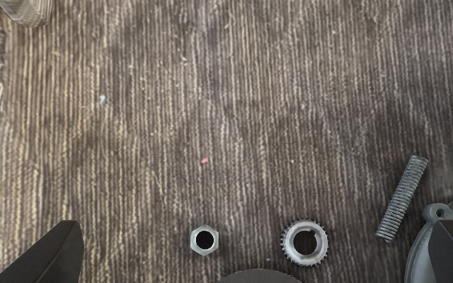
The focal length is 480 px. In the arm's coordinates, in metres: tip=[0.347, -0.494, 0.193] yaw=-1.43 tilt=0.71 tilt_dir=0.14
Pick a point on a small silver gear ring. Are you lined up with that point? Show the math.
Small silver gear ring: pixel (296, 236)
Where the gripper would land if lowered straight down: (238, 219)
Error right in the image ≈ 0.041 m
Error up in the image ≈ -0.012 m
Image right, in the arm's axes = (cos(yaw), sin(yaw)) = (cos(-1.43), sin(-1.43)) = (0.140, -0.990)
Image up, in the arm's axes = (-sin(yaw), cos(yaw)) = (0.990, 0.140)
Move = error right × image right + error up × image up = 0.041 × (0.140, -0.990) + (-0.012) × (0.990, 0.140) = (-0.006, -0.042) m
New position = tip + move = (0.347, -0.494) + (-0.006, -0.042) = (0.341, -0.536) m
Length of the move = √((-0.006)² + (-0.042)²) = 0.042 m
Lined up (within 0.02 m)? 0.042 ≥ 0.02, so no
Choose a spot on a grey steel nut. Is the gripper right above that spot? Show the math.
Grey steel nut: pixel (206, 244)
Where the gripper would land if lowered straight down: (238, 219)
Error right in the image ≈ -0.023 m
Error up in the image ≈ -0.017 m
Image right, in the arm's axes = (cos(yaw), sin(yaw)) = (cos(-1.43), sin(-1.43)) = (0.140, -0.990)
Image up, in the arm's axes = (-sin(yaw), cos(yaw)) = (0.990, 0.140)
Move = error right × image right + error up × image up = -0.023 × (0.140, -0.990) + (-0.017) × (0.990, 0.140) = (-0.020, 0.020) m
New position = tip + move = (0.347, -0.494) + (-0.020, 0.020) = (0.327, -0.474) m
Length of the move = √((-0.020)² + 0.020²) = 0.028 m
Lined up (within 0.02 m)? 0.028 ≥ 0.02, so no
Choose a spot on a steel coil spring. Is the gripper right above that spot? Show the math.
Steel coil spring: pixel (420, 168)
Where the gripper would land if lowered straight down: (238, 219)
Error right in the image ≈ 0.127 m
Error up in the image ≈ 0.035 m
Image right, in the arm's axes = (cos(yaw), sin(yaw)) = (cos(-1.43), sin(-1.43)) = (0.140, -0.990)
Image up, in the arm's axes = (-sin(yaw), cos(yaw)) = (0.990, 0.140)
Move = error right × image right + error up × image up = 0.127 × (0.140, -0.990) + 0.035 × (0.990, 0.140) = (0.052, -0.121) m
New position = tip + move = (0.347, -0.494) + (0.052, -0.121) = (0.399, -0.615) m
Length of the move = √(0.052² + (-0.121)²) = 0.132 m
Lined up (within 0.02 m)? 0.132 ≥ 0.02, so no
